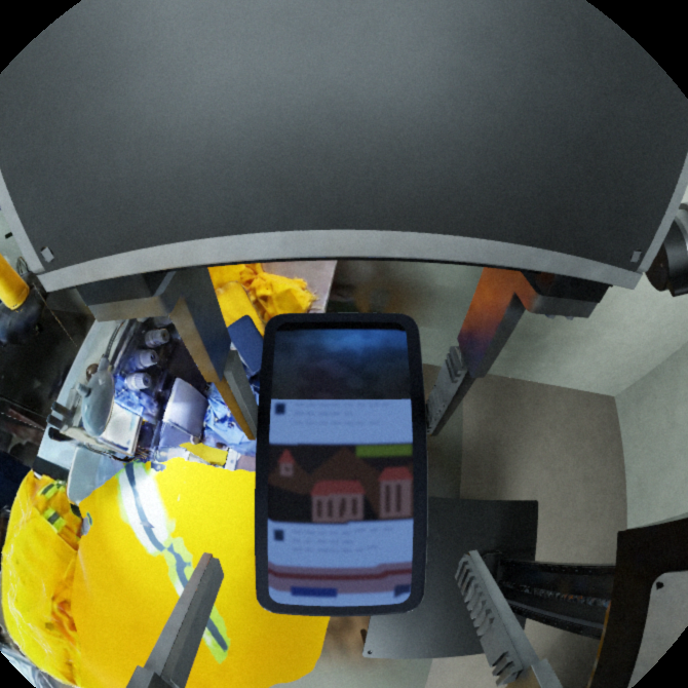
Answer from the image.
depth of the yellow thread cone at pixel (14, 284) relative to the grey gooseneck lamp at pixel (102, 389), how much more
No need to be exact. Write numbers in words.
five centimetres

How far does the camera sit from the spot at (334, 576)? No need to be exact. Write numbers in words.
eleven centimetres

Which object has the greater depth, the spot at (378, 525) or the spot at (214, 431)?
the spot at (214, 431)

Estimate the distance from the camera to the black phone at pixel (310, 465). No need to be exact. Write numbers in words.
thirteen centimetres

